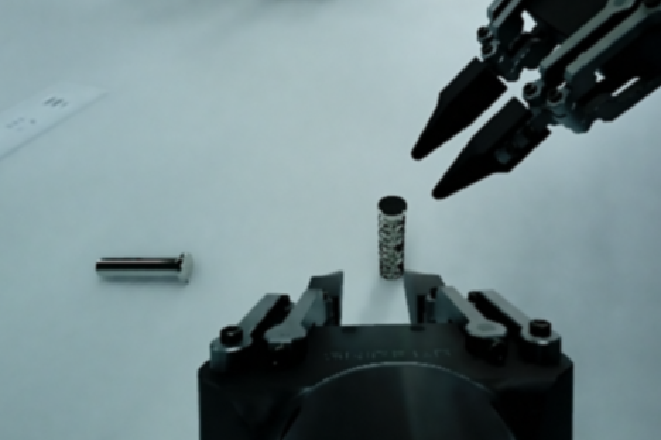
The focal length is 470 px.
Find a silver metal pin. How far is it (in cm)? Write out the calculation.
Position in the image: (117, 268)
Opposite edges: (96, 266), (193, 266)
Span in pixels = 193 - 96 = 97 px
Actual span ≈ 6.0 cm
Distance from the camera = focal length * actual span / span in pixels = 470 * 6.0 / 97 = 29.1 cm
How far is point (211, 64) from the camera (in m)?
0.549
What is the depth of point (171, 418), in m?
0.233
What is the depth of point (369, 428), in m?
0.071
